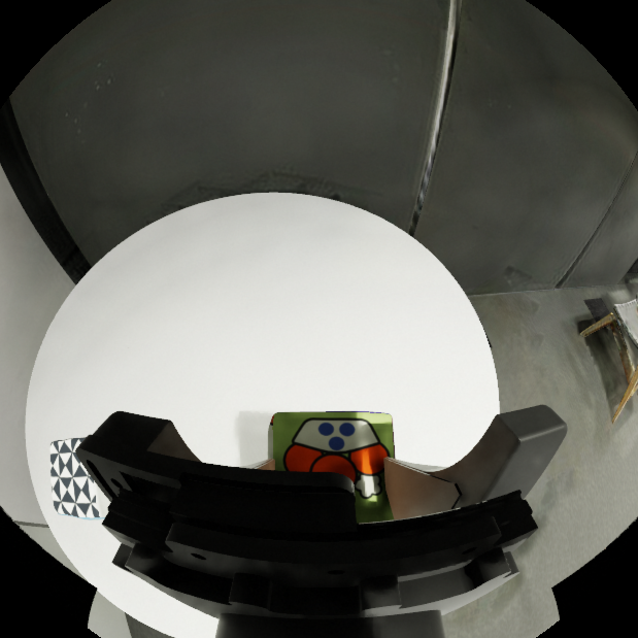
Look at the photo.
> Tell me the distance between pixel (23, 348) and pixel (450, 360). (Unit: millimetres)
It's about 1230 millimeters.
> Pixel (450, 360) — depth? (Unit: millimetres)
Estimated at 389 millimeters.
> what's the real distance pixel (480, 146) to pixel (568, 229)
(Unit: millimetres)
Estimated: 957 millimeters.
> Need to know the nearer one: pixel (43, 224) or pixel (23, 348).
Pixel (23, 348) is closer.
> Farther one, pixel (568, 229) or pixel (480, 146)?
Pixel (568, 229) is the farther one.
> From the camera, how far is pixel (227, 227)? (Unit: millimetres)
598 millimeters.
